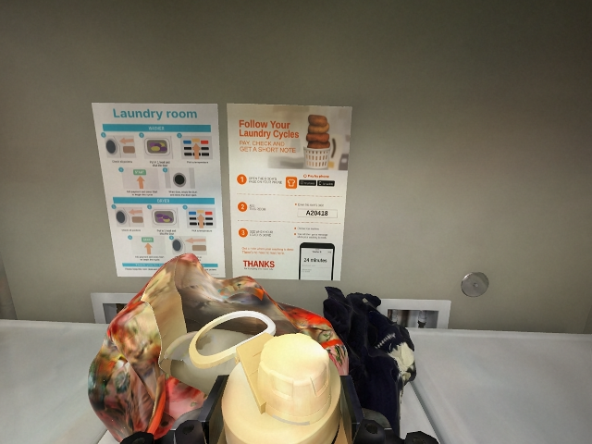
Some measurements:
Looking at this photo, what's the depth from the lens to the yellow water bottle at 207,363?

around 7 inches

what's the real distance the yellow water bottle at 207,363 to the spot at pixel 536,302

around 50 inches

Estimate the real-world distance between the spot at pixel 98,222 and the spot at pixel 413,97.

around 45 inches

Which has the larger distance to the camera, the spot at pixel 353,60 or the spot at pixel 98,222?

the spot at pixel 98,222

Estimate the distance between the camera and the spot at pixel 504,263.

around 37 inches

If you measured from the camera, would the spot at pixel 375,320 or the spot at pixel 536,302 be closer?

the spot at pixel 375,320

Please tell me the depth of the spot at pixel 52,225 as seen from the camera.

around 36 inches

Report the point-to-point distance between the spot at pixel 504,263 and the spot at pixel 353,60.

around 35 inches

